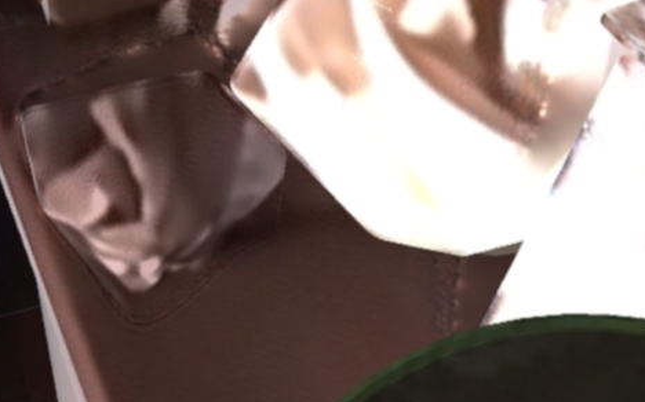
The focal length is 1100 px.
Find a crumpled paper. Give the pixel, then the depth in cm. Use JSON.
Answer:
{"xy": [157, 200], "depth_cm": 34.9}

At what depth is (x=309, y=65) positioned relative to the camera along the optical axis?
36.9 cm

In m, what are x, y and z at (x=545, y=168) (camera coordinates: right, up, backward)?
(0.064, 0.009, -0.320)

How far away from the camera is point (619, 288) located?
26.3 centimetres

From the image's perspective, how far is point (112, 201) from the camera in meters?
0.35

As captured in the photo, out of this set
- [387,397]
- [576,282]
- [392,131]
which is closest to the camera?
[387,397]

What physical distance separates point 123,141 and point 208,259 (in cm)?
5.4

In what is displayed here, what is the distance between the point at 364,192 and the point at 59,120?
0.400 ft

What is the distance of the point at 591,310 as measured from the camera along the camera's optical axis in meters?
0.28

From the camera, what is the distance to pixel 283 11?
0.38 metres

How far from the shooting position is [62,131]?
0.40 meters

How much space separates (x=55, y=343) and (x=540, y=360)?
2.535 feet

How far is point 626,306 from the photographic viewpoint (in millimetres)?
263

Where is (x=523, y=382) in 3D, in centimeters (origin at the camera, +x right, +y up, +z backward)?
(3.0, -2.7, -16.7)

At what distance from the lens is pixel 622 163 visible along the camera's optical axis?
24.7 cm

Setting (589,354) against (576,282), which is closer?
(589,354)

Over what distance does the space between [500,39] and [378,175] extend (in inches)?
2.32
